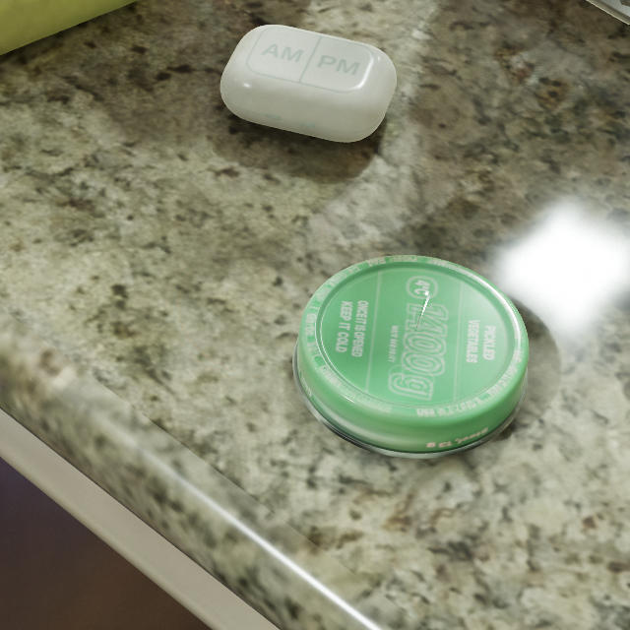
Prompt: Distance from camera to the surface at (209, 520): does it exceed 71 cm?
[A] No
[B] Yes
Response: [A]

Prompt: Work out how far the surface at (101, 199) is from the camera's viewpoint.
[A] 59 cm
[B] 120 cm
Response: [A]

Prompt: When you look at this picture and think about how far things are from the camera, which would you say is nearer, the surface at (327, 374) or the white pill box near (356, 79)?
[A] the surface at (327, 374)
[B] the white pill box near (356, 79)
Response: [A]

